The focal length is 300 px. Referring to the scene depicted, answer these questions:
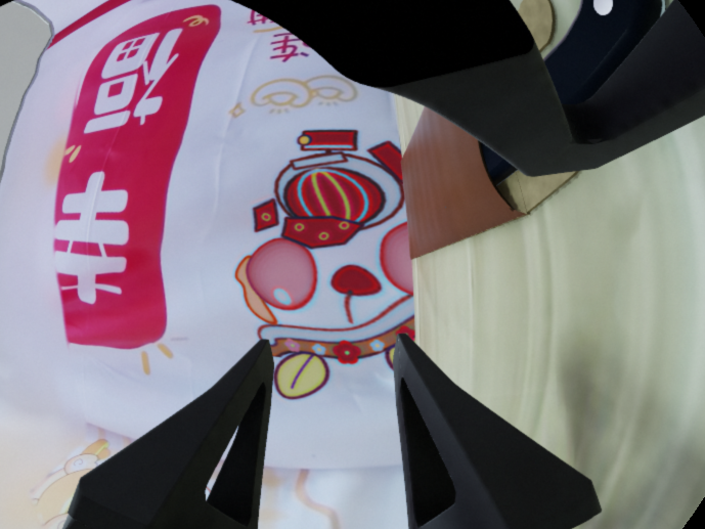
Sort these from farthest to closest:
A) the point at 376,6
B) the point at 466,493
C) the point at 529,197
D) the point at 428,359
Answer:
the point at 529,197 → the point at 428,359 → the point at 466,493 → the point at 376,6

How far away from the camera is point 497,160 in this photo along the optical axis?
113 mm

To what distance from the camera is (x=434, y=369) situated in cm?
7.1

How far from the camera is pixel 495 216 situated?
0.13 meters

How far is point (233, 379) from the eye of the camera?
6.9 centimetres

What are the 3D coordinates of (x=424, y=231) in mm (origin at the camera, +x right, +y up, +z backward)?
(62, 28, -250)

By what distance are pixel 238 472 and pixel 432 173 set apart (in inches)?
8.20

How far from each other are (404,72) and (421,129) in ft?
0.76

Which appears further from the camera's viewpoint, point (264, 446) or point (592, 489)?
point (264, 446)

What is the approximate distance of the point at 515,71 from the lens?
13mm

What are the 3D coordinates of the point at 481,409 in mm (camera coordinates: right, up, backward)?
(27, -30, -53)

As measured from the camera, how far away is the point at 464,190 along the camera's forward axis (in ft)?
0.50

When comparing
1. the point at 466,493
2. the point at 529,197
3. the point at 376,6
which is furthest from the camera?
the point at 529,197

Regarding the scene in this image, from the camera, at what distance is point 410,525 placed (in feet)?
0.21

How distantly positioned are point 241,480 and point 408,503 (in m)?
0.05

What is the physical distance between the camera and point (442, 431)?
5.2cm

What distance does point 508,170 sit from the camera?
112mm

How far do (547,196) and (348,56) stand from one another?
0.11 metres

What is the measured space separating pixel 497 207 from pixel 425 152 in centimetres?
11.2

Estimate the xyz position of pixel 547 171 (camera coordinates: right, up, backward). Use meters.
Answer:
(0.030, 0.014, -0.037)

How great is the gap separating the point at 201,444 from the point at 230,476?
0.134 feet

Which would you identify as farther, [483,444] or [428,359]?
[428,359]
